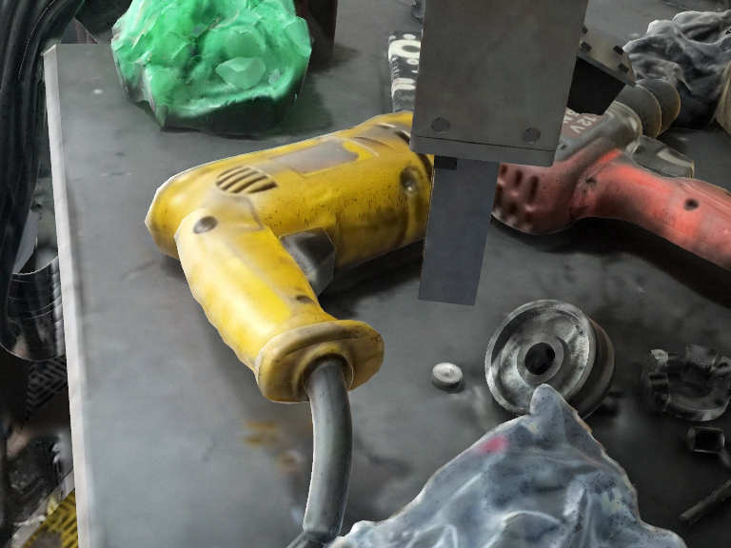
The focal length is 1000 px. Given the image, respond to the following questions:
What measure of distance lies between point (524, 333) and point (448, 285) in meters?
0.062

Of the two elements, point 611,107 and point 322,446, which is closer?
point 322,446

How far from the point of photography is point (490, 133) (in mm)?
293

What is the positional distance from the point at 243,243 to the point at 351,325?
88 millimetres

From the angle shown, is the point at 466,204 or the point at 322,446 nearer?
the point at 322,446

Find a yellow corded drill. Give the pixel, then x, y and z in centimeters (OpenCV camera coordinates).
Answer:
(335, 191), at (-1.4, -3.9, 47.6)

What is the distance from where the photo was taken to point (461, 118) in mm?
291

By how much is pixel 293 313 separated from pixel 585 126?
268 mm

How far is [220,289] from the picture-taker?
1.329 feet

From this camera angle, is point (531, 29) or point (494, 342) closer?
point (531, 29)

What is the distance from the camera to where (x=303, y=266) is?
43.3 cm

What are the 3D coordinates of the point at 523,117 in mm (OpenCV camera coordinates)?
(46, -45, 289)

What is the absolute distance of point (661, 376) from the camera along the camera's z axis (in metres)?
0.459

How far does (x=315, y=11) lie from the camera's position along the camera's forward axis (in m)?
0.697

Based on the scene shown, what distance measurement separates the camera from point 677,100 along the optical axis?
658mm

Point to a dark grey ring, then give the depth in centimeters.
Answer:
(659, 362), 46.7 centimeters

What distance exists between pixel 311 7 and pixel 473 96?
43.0cm

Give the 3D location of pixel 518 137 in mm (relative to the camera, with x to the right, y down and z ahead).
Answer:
(45, -40, 293)

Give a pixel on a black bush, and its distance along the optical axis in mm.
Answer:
(701, 437), 433 mm

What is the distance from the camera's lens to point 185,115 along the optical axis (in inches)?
24.41
